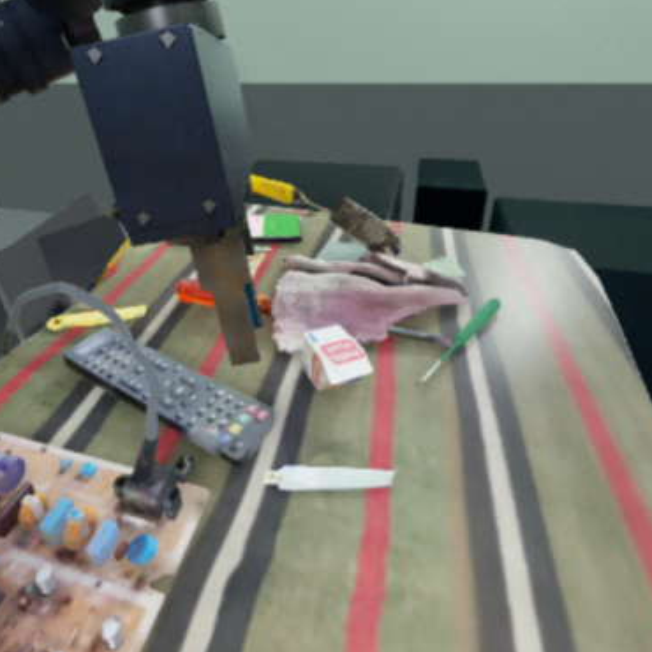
- the pinkish purple rag near <362, 279> or pixel <101, 471> farther away: pinkish purple rag near <362, 279>
- straight-line distance the pinkish purple rag near <362, 279> to the grey power cord near <80, 295> (centimetres): 26.4
- more remote of the grey power cord near <80, 295> and pixel <231, 399>: pixel <231, 399>
- depth excess of the ribbed curved cylinder near <358, 217> over pixel <106, 633> (centimetres): 25.7
- pixel <50, 570> depth (centimetres): 23.8
